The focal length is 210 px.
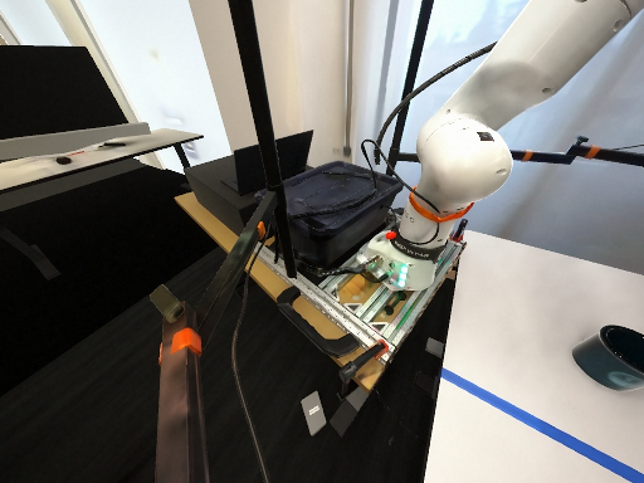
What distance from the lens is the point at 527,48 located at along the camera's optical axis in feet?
0.848

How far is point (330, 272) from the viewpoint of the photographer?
58.2cm

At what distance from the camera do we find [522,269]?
2.252 feet

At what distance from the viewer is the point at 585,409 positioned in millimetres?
412

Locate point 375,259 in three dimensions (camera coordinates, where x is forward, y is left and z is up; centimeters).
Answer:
(56.0, -14.5, -4.9)

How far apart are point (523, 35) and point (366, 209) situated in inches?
14.61

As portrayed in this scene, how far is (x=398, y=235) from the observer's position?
0.511 metres

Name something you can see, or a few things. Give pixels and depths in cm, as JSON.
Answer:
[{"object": "dark mug", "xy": [616, 345], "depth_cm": 46.0}]

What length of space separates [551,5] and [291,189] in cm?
59.4

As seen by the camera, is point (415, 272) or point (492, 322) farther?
point (492, 322)

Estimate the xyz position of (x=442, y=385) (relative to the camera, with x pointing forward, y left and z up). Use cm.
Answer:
(44.9, -26.1, -31.3)

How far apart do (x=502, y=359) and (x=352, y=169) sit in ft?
2.299

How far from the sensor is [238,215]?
672 millimetres

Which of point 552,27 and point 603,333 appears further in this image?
point 603,333

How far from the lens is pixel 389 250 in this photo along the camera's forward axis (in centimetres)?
54.1

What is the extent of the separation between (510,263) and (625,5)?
0.669 meters

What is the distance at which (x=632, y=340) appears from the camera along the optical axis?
0.439 meters
